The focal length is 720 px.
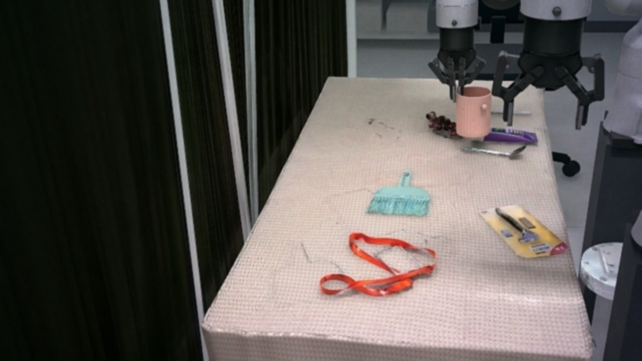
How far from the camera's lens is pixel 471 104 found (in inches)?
62.33

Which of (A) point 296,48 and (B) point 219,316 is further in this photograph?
(A) point 296,48

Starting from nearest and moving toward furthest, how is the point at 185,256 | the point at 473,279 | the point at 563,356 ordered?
1. the point at 563,356
2. the point at 185,256
3. the point at 473,279

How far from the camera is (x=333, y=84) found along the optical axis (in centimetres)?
211.3

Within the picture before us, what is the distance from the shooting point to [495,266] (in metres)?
1.258

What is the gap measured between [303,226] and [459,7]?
1.847ft

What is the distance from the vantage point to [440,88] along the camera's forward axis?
2.049 m

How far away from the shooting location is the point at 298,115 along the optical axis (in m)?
2.367

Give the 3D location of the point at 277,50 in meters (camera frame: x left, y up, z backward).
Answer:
(0.128, 0.388, -2.149)

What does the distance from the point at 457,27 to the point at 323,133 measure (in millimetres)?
451

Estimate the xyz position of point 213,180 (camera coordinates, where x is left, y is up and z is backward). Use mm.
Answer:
(209, 1, -1402)

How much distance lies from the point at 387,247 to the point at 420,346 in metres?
0.271

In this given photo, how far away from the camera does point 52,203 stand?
80.7 centimetres

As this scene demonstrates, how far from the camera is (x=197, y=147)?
4.168ft

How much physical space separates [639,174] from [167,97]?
3.853 feet

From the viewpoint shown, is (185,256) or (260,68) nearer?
(185,256)

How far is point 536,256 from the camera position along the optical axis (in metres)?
1.274
